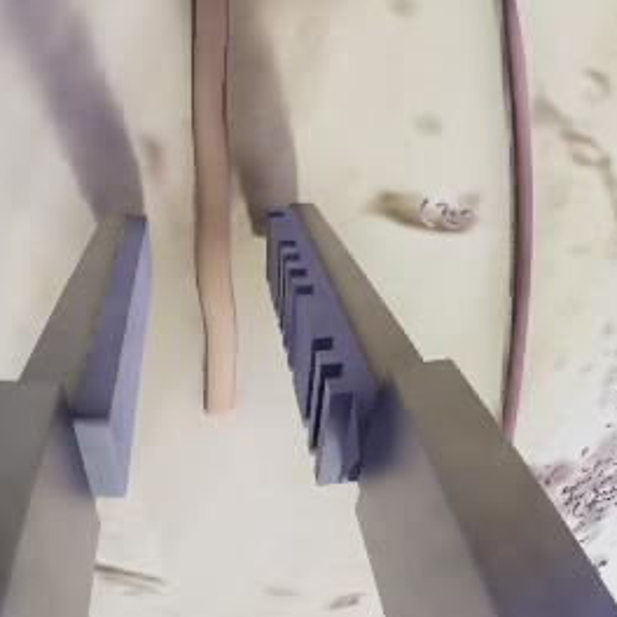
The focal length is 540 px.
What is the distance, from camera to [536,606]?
2.4cm

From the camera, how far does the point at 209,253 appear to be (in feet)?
0.28

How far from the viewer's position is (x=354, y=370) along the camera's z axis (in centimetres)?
4.7

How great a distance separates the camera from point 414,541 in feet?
0.12

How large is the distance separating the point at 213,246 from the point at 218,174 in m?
0.01

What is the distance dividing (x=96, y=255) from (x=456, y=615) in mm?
55

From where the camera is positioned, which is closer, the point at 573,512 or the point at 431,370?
the point at 431,370

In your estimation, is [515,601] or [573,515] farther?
[573,515]

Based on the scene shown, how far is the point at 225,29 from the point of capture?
72 mm

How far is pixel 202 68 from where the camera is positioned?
73 millimetres

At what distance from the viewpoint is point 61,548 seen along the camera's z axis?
0.109 ft

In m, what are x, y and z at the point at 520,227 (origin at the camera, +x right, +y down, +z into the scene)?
(0.040, -0.014, 0.095)

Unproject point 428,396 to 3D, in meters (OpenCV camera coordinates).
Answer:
(0.009, 0.007, 0.039)

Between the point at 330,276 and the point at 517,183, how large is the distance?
0.05 metres

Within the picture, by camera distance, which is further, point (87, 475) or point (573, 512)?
point (573, 512)

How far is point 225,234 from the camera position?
84 millimetres

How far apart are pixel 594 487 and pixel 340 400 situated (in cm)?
13.0
